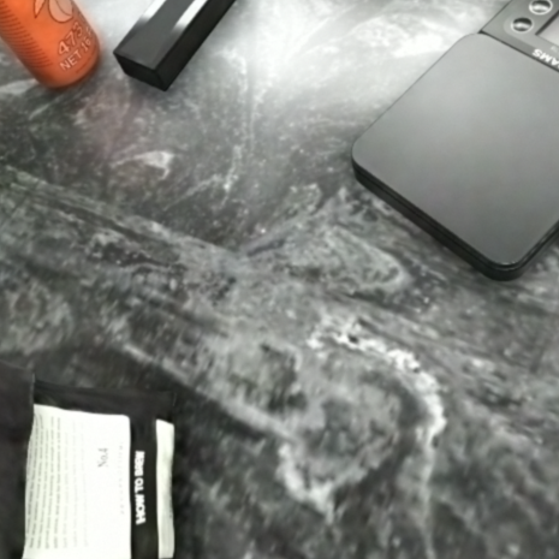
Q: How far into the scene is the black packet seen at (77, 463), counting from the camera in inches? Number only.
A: 13.7
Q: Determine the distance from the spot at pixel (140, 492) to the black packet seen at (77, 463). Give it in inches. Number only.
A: 1.6
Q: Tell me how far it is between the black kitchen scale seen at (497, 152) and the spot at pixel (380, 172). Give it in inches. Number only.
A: 2.7
